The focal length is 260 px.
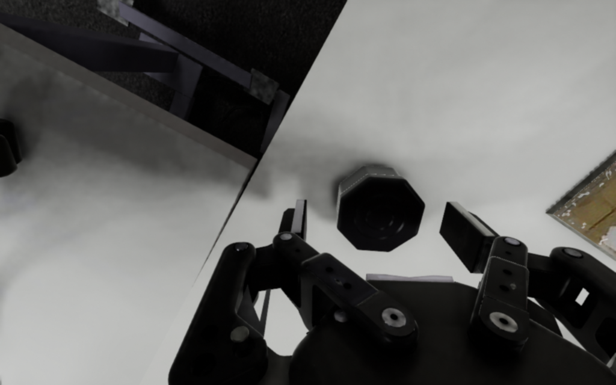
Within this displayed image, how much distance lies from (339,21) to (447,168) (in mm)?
112

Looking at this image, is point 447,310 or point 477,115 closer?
point 447,310

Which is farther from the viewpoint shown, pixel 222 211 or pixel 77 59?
pixel 77 59

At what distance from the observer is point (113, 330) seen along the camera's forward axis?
249 millimetres

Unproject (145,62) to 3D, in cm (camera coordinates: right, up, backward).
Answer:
(-38.3, 30.5, -61.1)

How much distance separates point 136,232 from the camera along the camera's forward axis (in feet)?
0.661

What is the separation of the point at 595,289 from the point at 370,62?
0.138m

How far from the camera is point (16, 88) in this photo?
16.1 cm

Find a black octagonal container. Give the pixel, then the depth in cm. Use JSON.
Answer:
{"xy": [372, 196], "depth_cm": 15.2}

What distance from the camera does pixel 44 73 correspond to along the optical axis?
0.156m

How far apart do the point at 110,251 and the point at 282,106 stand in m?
0.708

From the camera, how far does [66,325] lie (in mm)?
249

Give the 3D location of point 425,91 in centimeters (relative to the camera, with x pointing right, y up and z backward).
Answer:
(6.9, 5.9, -15.3)

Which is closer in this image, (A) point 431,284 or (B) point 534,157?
(A) point 431,284

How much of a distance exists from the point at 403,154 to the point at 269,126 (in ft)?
2.443

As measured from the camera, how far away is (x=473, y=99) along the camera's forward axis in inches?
6.06

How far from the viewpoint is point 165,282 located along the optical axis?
22.2 cm

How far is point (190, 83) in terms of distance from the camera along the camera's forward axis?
760 millimetres
